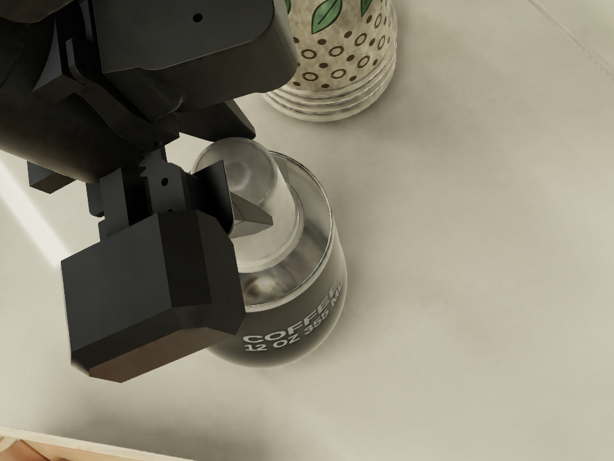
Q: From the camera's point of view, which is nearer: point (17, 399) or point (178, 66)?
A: point (178, 66)
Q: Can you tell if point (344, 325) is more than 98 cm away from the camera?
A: no
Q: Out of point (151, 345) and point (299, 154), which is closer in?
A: point (151, 345)
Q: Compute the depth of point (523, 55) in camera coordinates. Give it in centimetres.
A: approx. 67.0 cm
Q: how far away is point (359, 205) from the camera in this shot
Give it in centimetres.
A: approx. 63.6 cm
